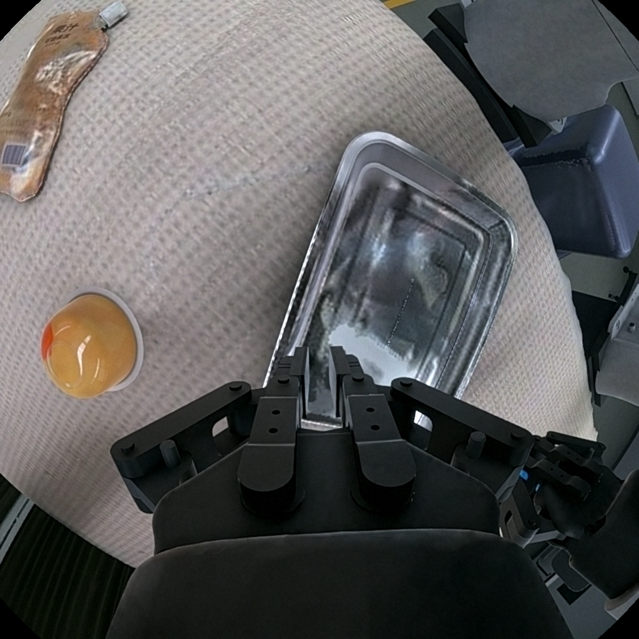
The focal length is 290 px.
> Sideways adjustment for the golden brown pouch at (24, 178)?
The lateral shift required before the jaws line up with the golden brown pouch at (24, 178) is 9.2in to the left.
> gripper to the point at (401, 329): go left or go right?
To center on the point at (401, 329), the arm must translate right.
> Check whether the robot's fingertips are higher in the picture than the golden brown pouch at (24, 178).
No.
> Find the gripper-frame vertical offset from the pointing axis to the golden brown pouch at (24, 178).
The gripper's vertical error to the golden brown pouch at (24, 178), expressed in its own frame, is 5.5in up.
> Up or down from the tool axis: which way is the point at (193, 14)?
To aim directly at the point at (193, 14), the end effector must shift, in its own frame, up.
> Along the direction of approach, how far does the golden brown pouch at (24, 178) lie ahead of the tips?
Moving straight along its axis, the tool tip reaches the level of the golden brown pouch at (24, 178) after 0.6in.
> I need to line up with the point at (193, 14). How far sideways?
The side offset from the fingertips to the point at (193, 14) works out to 4.0in to the left.
